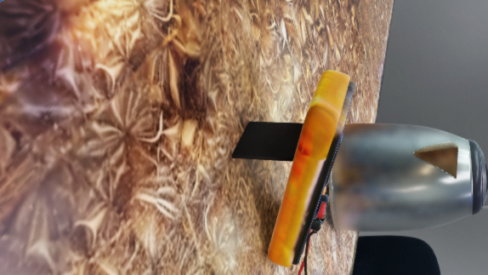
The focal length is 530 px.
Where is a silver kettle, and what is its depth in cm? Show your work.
Pixel: (451, 169)
Edge pixels: (409, 124), (409, 230)
Apparent size = 230 - 124 = 106 px
Physical size ≈ 14.0 cm
Distance from the camera = focal length × physical size / apparent size = 530 × 14.0 / 106 = 70.0 cm
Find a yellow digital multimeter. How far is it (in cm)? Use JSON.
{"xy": [296, 213], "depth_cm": 46.1}
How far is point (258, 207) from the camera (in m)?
0.512
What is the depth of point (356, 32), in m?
1.071
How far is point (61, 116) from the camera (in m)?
0.283
